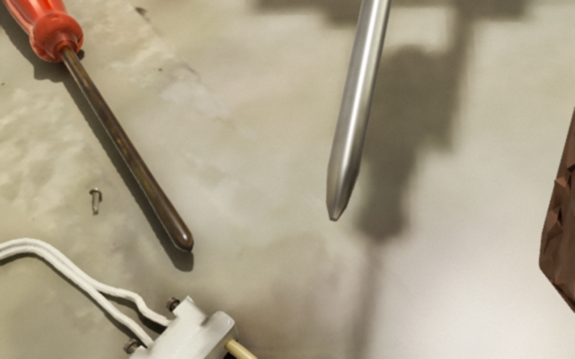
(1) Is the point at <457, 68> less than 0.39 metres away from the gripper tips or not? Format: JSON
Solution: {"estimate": true}
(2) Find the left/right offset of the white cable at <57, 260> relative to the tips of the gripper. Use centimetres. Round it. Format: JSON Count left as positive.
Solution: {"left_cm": 8}
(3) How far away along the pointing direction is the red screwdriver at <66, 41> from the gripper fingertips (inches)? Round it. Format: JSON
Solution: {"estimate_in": 9}
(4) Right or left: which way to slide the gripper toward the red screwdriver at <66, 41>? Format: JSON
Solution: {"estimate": "left"}
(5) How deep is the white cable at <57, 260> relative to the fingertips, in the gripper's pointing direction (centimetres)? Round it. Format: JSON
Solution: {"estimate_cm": 14}
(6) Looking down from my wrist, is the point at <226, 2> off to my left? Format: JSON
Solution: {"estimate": true}
